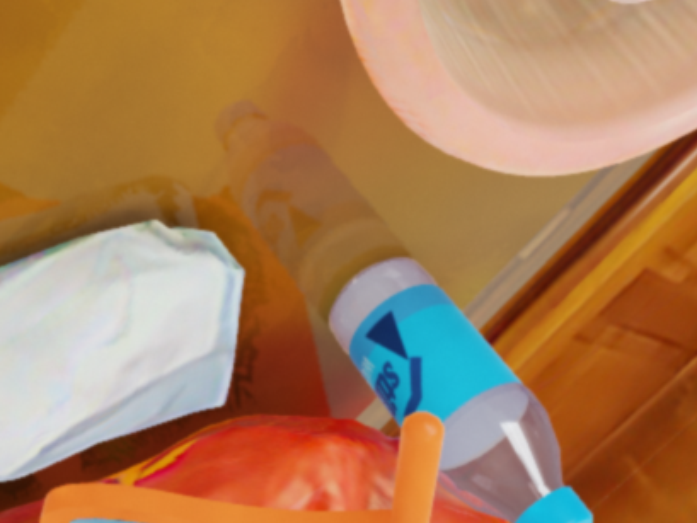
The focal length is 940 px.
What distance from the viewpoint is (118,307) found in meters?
0.346

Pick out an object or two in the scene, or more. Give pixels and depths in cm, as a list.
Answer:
- water bottle [438,377]: 42.0 cm

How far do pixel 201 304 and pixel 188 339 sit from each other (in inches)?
0.74

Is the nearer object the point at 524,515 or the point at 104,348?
the point at 104,348

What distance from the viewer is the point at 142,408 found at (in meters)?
0.382

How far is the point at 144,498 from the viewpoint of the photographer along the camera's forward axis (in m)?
0.108

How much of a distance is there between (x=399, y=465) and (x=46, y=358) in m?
0.255

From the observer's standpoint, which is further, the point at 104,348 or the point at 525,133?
the point at 104,348

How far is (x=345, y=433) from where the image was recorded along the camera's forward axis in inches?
16.41

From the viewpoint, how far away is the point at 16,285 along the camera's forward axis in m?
0.333

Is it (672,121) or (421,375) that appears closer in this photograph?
(672,121)

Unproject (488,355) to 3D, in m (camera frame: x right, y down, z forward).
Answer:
(0.064, 0.043, 0.432)

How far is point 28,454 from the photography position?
1.122 feet

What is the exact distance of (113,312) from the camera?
0.345 m

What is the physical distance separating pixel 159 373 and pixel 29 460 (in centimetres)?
5.9

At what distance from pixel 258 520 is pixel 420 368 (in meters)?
0.319

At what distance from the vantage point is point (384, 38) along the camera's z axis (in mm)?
223

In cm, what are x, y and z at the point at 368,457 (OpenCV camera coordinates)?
(0.9, 8.5, 40.6)
